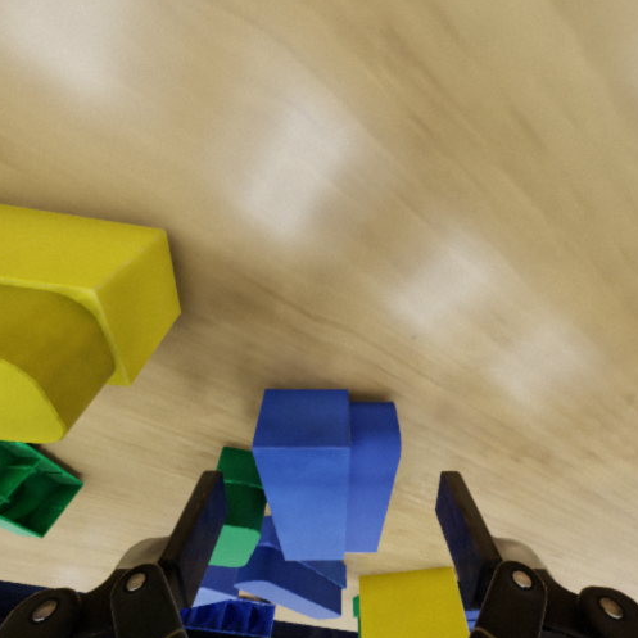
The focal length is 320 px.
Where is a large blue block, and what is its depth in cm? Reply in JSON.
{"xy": [325, 501], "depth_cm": 14.8}
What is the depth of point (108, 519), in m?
0.236
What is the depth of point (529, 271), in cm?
10.7
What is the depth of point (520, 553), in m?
0.094
